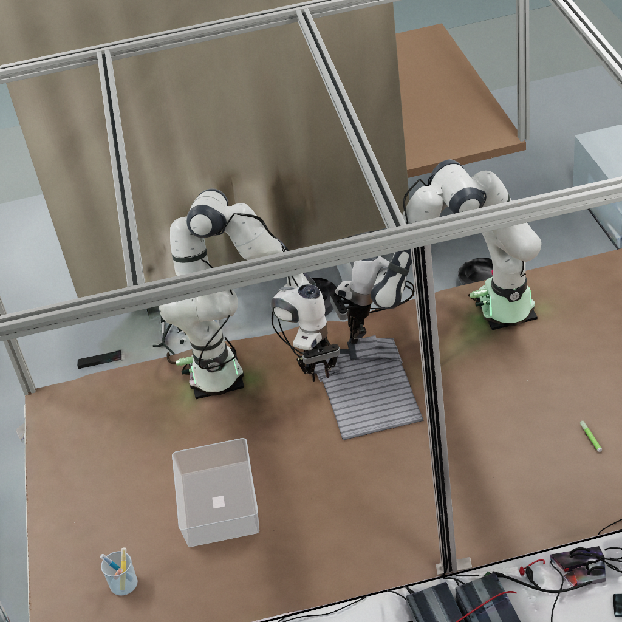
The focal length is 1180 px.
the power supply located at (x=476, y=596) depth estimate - 3.25m
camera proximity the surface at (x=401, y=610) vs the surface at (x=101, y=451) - The surface at (x=401, y=610)
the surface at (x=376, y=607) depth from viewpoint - 3.31m
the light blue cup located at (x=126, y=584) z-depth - 3.42m
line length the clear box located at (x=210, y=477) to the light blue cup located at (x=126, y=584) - 0.47m
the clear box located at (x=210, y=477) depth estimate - 3.75m
